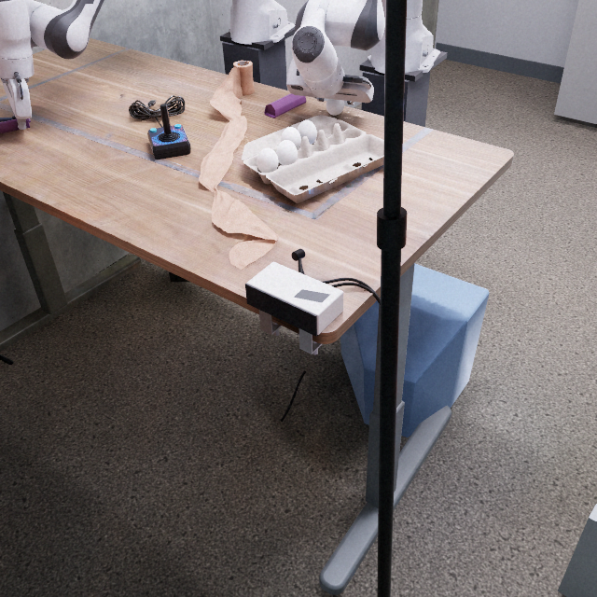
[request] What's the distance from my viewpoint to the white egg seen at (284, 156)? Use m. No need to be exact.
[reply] 1.4
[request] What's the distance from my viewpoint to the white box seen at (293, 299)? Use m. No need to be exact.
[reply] 1.0
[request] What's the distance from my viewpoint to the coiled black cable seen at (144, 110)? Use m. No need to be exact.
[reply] 1.7
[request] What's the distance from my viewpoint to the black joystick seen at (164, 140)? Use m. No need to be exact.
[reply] 1.5
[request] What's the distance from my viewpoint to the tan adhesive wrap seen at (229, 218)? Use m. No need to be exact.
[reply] 1.3
